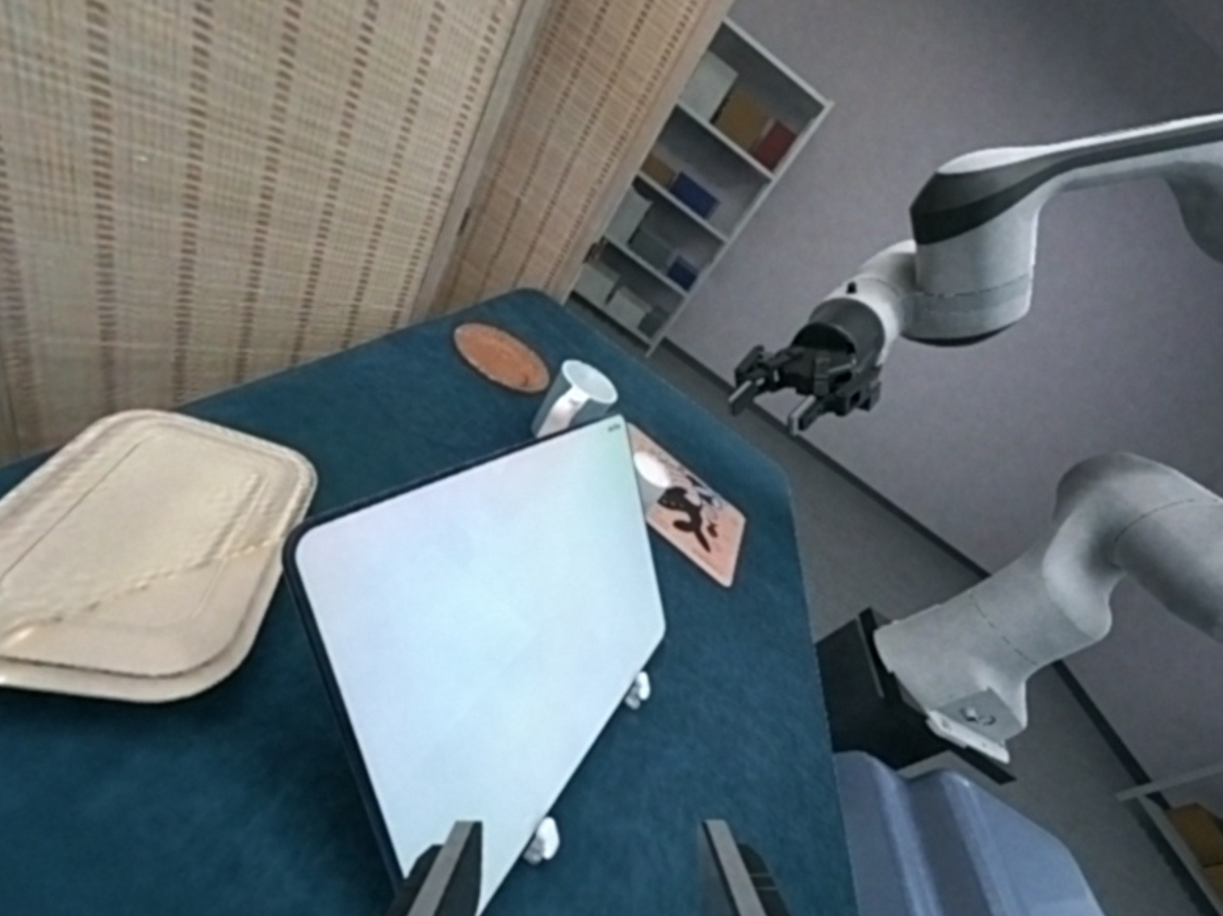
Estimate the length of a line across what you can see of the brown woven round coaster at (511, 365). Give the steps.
Physical size ≈ 15.2 cm
Opposite edges: (457, 328), (545, 386)
Apparent size = √((545 − 457)² + (386 − 328)²) = 105 px
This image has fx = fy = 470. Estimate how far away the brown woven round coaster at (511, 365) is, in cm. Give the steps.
Distance from the camera = focal length × physical size ÷ apparent size = 470 × 15.2 ÷ 105 = 68.0 cm
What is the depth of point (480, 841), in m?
0.126
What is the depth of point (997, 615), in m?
0.590
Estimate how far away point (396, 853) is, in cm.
20.5
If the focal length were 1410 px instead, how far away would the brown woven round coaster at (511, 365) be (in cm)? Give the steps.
Distance from the camera = focal length × physical size ÷ apparent size = 1410 × 15.2 ÷ 105 = 204.1 cm
